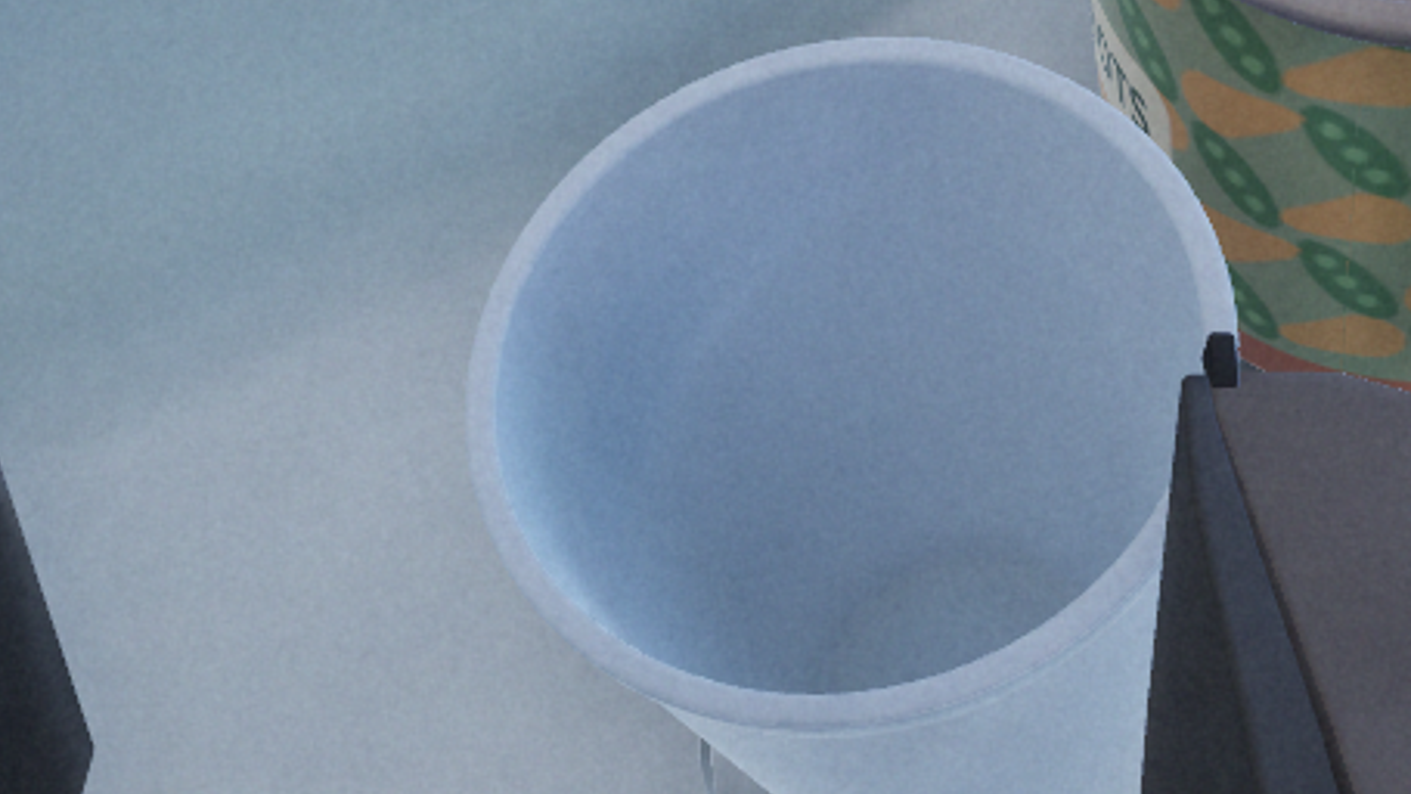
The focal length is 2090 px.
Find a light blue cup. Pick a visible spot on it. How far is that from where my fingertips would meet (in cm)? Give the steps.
Where the fingertips would meet: pixel (593, 578), depth: about 9.8 cm
Light blue cup: pixel (866, 504), depth: about 18.0 cm
Forward = object depth - fingertip depth = 18.0 - 9.8 = 8.2 cm
Right of the fingertips: about 1.2 cm
Down from the fingertips: about -0.2 cm
Straight-line distance = sqrt(forward^2 + right^2 + down^2) = sqrt(8.2^2 + 1.2^2 + (-0.2)^2) = 8.3 cm
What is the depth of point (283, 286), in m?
0.218
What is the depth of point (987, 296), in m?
0.156
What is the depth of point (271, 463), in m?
0.212
